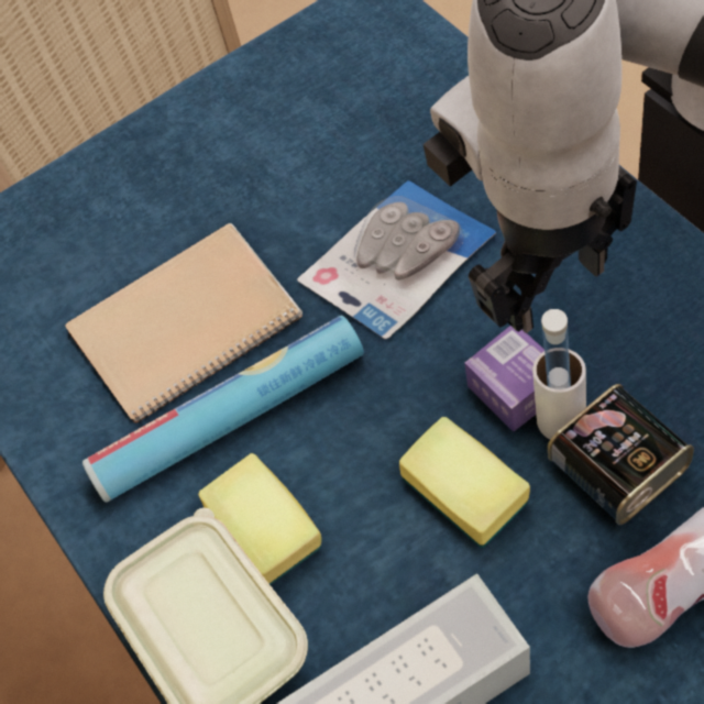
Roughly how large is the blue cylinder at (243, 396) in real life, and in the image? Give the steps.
Real span ≈ 29.2 cm
Edges: (92, 482), (355, 333)
Span in pixels = √((355 - 92)² + (482 - 333)²) = 302 px
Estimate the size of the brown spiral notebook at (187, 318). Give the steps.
Real span ≈ 20.9 cm
Edges: (100, 375), (267, 267)
Span in pixels = √((267 - 100)² + (375 - 267)²) = 199 px
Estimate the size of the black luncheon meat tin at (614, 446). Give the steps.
Real span ≈ 10.5 cm
Edges: (579, 413), (662, 491)
Span in pixels = √((662 - 579)² + (491 - 413)²) = 114 px
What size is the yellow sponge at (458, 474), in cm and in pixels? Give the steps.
Real span ≈ 11.3 cm
Edges: (418, 439), (510, 520)
Span in pixels = √((510 - 418)² + (520 - 439)²) = 123 px
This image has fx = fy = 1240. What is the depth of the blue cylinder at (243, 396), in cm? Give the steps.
Depth = focal length × real span / span in pixels = 1240 × 29.2 / 302 = 119.9 cm
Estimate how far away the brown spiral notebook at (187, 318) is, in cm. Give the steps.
Depth = focal length × real span / span in pixels = 1240 × 20.9 / 199 = 130.2 cm
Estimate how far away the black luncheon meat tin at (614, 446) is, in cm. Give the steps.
Depth = focal length × real span / span in pixels = 1240 × 10.5 / 114 = 114.2 cm
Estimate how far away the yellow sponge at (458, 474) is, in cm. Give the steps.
Depth = focal length × real span / span in pixels = 1240 × 11.3 / 123 = 113.9 cm
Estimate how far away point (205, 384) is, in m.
1.271
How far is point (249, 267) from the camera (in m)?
1.330
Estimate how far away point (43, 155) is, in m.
1.877
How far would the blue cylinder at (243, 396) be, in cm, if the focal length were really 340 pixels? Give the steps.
Depth = focal length × real span / span in pixels = 340 × 29.2 / 302 = 32.9 cm
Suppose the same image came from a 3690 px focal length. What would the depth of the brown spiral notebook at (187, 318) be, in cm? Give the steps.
Depth = focal length × real span / span in pixels = 3690 × 20.9 / 199 = 387.5 cm
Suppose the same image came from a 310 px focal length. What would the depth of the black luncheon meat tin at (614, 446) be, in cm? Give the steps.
Depth = focal length × real span / span in pixels = 310 × 10.5 / 114 = 28.6 cm
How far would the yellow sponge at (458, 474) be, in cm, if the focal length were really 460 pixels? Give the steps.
Depth = focal length × real span / span in pixels = 460 × 11.3 / 123 = 42.3 cm
